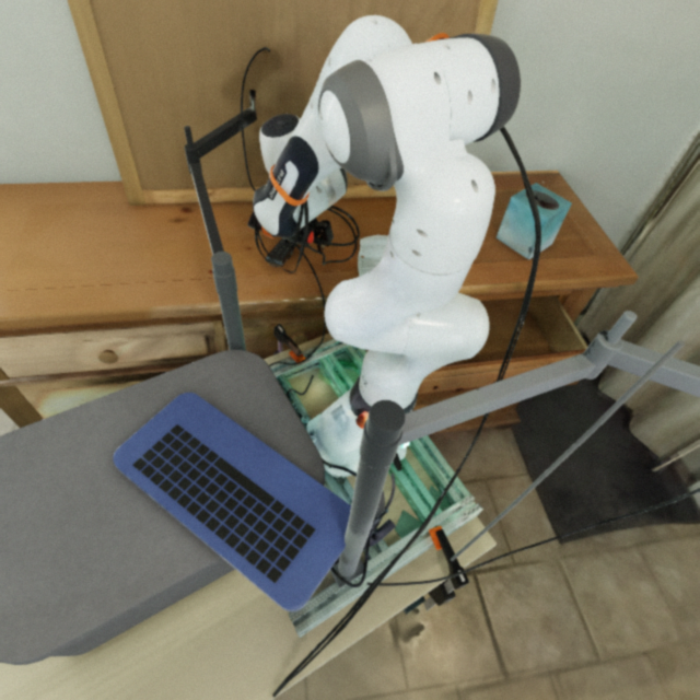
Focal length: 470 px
(1) Can you tell me whether the blue keyboard at (x=237, y=509) or the drawer at (x=154, y=339) is closer to the camera? Answer in a sentence.
Solution: It looks like the blue keyboard is nearer.
(2) For the surface at (x=373, y=371) and the surface at (x=514, y=594), whose distance to the camera is larger? Answer in a sentence.
Solution: The surface at (x=514, y=594) is the more distant one.
(3) what is distance of the surface at (x=579, y=300) to the camera
Tell me briefly.
Solution: 54 inches from the camera.
